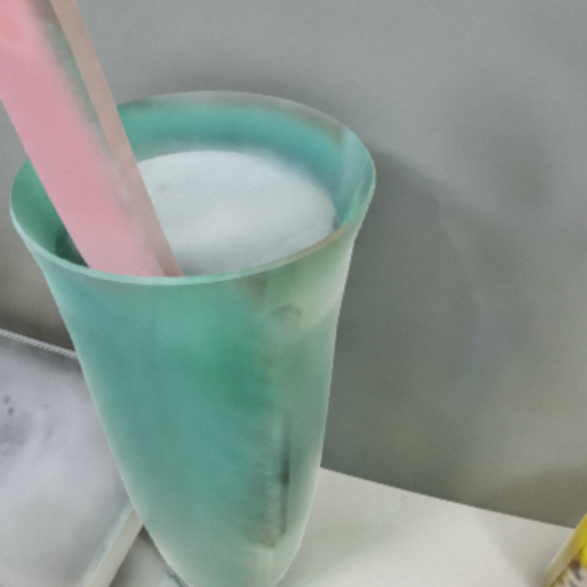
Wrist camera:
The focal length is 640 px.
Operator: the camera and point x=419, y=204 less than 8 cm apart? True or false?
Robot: False
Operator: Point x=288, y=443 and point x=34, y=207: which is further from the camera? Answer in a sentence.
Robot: The farther one is point x=288, y=443.
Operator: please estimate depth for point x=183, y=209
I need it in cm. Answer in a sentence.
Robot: The camera is 13.4 cm from point x=183, y=209.
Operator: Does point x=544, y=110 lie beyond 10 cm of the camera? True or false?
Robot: True
